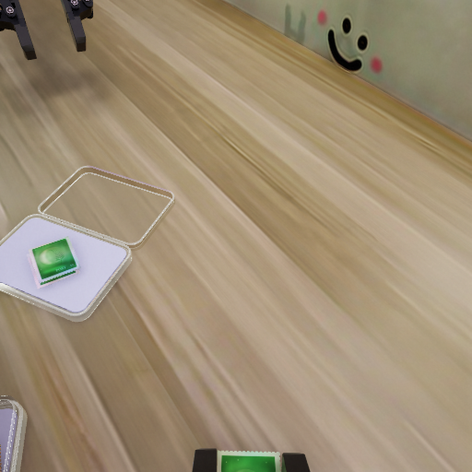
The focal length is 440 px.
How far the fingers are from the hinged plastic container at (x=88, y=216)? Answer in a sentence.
I'd put it at 204 mm.
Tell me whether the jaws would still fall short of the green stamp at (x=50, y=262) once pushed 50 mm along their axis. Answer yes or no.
Yes.
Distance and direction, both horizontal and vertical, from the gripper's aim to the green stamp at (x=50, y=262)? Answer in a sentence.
Move 114 mm to the left and 51 mm up to align with the green stamp at (x=50, y=262).
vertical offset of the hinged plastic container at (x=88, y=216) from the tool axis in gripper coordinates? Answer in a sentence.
For the arm to point straight at the hinged plastic container at (x=88, y=216), its up/down shift in the gripper frame is 73 mm up.
